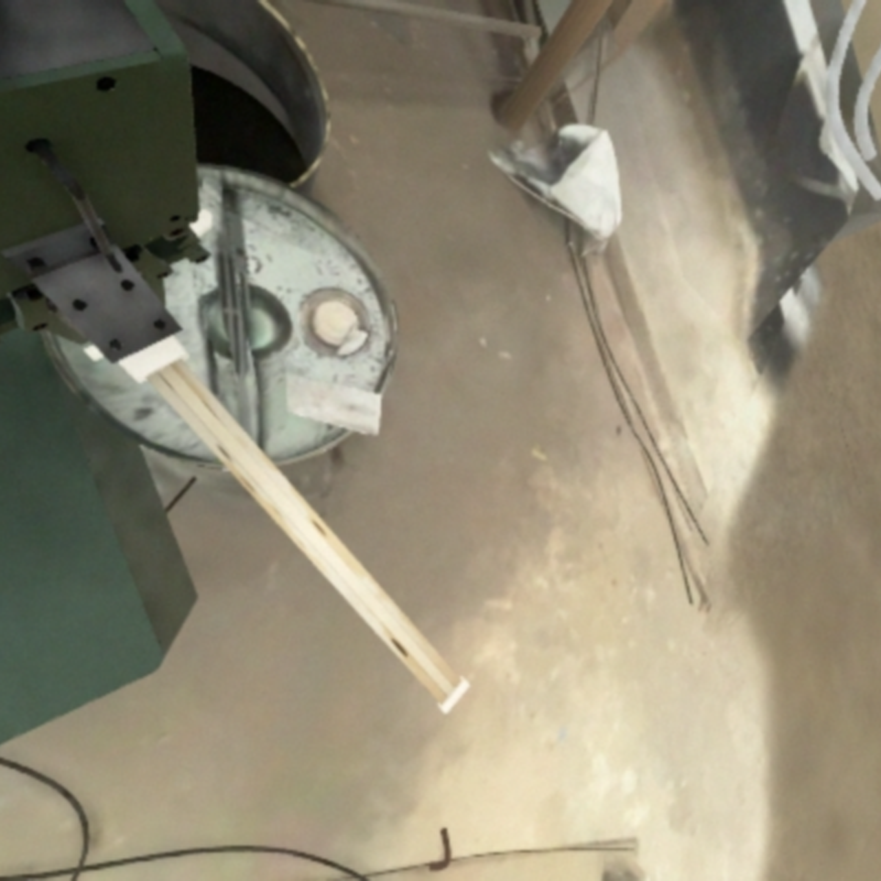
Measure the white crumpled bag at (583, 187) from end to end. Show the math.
Real span ≈ 28.2 cm
Endpoints: (545, 141), (616, 228)
Span in the image = √((616 − 545)² + (228 − 141)²) = 112 px
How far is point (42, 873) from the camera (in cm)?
53.2
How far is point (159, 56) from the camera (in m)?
0.097
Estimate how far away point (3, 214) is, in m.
0.113
